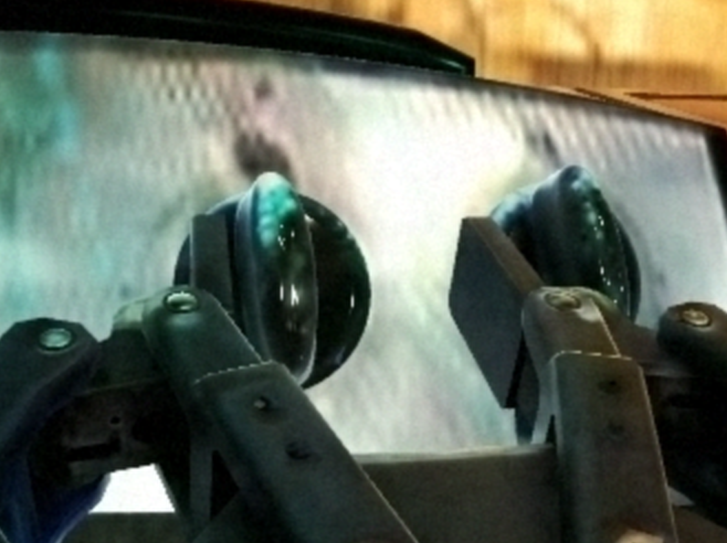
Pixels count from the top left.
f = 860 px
So is pixel <449, 537> further from the camera than 4 centimeters, would you say?
a: No b: Yes
b: Yes
Depth reading at pixel <467, 391>?
a: 21.0 centimeters b: 45.9 centimeters c: 218.8 centimeters d: 100.2 centimeters
a: 21.0 centimeters
Pixel <294, 462> or pixel <588, 76>, farther from camera?
a: pixel <588, 76> b: pixel <294, 462>
a: pixel <588, 76>
I wonder if pixel <118, 29> is further away from the camera than pixel <412, 299>.
a: Yes b: No
a: Yes
Please tell me the depth of pixel <458, 36> as seen from the camera.
a: 57.4 centimeters b: 30.0 centimeters c: 109.7 centimeters d: 209.7 centimeters
c: 109.7 centimeters
What is the direct line distance between pixel <412, 299> and pixel <467, 391>?
a: 1.4 centimeters b: 0.7 centimeters c: 2.7 centimeters
c: 2.7 centimeters
Now find how far pixel <449, 537> is from pixel <458, 36>.
a: 173.5 centimeters b: 106.9 centimeters
b: 106.9 centimeters
